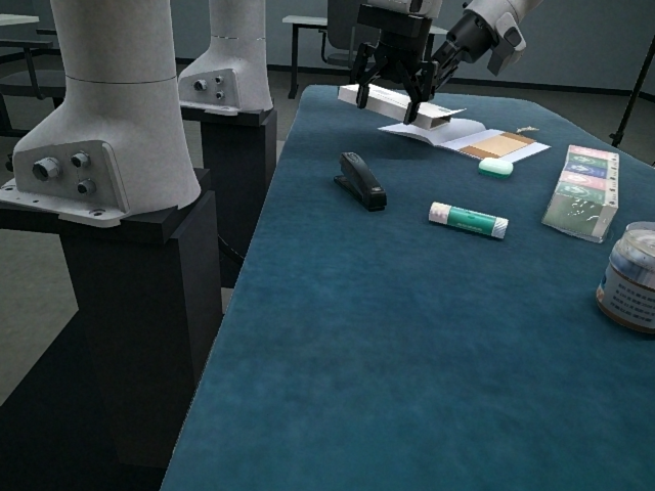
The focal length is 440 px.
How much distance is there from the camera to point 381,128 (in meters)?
0.958

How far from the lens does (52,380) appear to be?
1.084 meters

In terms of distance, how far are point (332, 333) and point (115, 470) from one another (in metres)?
0.776

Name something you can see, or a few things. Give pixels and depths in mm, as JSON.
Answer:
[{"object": "round jar", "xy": [622, 303], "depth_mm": 400}, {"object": "open white notebook", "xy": [456, 140], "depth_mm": 897}, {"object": "black stapler", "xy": [363, 179], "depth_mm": 597}, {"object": "earbud case", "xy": [504, 169], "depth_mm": 726}]

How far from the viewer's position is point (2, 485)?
0.856 metres

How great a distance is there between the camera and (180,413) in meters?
0.648

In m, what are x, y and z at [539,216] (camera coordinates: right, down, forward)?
(0.294, -0.040, 0.615)

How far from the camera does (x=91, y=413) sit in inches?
39.70

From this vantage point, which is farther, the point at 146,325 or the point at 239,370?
the point at 146,325

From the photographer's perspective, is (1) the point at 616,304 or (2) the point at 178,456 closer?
(2) the point at 178,456

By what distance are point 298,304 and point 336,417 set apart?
0.419ft

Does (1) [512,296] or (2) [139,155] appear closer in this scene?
(1) [512,296]

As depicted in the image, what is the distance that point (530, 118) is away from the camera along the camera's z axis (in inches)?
45.39

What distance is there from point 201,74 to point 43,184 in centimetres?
49.9

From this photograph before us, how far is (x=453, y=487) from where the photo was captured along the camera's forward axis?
26.4 cm

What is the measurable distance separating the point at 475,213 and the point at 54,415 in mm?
1005

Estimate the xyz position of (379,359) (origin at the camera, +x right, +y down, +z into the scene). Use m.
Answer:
(0.041, 0.091, 0.353)

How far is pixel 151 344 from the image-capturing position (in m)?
0.584
